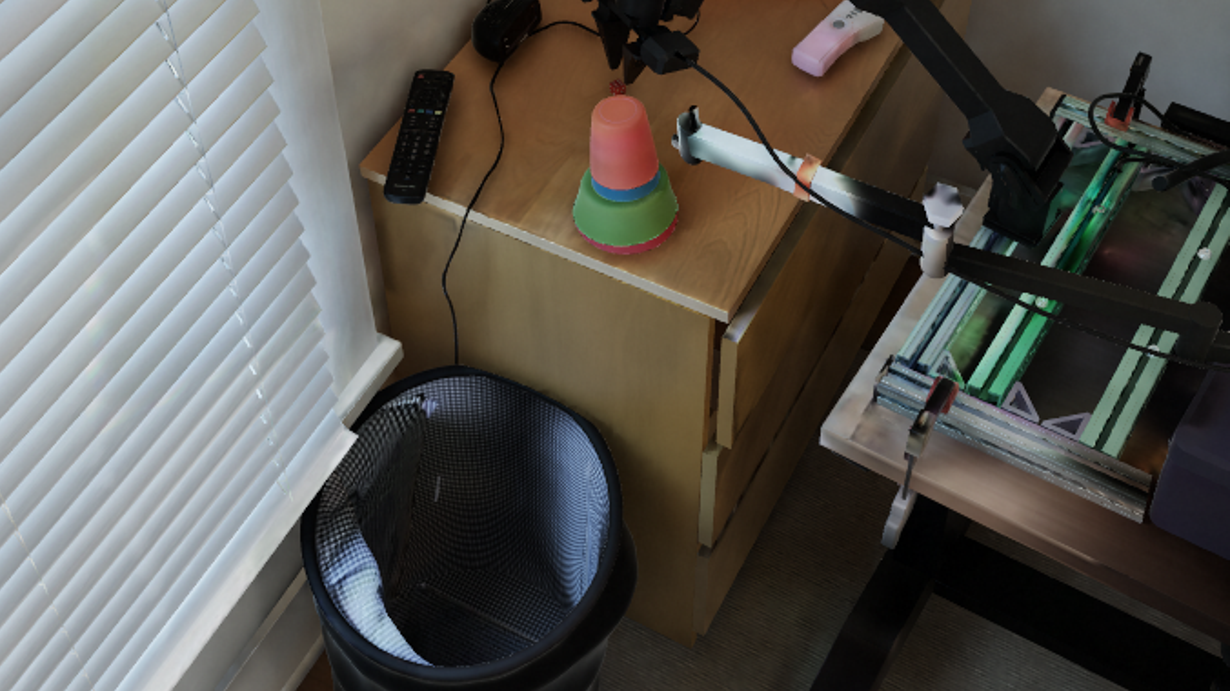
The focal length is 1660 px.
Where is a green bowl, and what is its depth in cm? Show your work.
Location: (654, 211)
Endpoints: (573, 209), (676, 201)
Apparent size = √((676 - 573)² + (209 - 201)²) = 103 px
Actual size ≈ 11.7 cm
Depth = focal length · actual size / apparent size = 1660 · 11.7 / 103 = 188.6 cm
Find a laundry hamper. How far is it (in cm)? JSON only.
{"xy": [433, 560], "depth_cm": 239.5}
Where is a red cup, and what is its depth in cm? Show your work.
Location: (637, 164)
Endpoints: (624, 94), (624, 190)
Apparent size = 190 - 94 = 96 px
Actual size ≈ 10.6 cm
Depth = focal length · actual size / apparent size = 1660 · 10.6 / 96 = 183.3 cm
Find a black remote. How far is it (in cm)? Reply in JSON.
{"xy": [413, 188], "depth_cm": 191.4}
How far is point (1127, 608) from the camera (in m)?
2.357
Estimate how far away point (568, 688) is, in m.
2.063
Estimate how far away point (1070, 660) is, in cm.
219.5
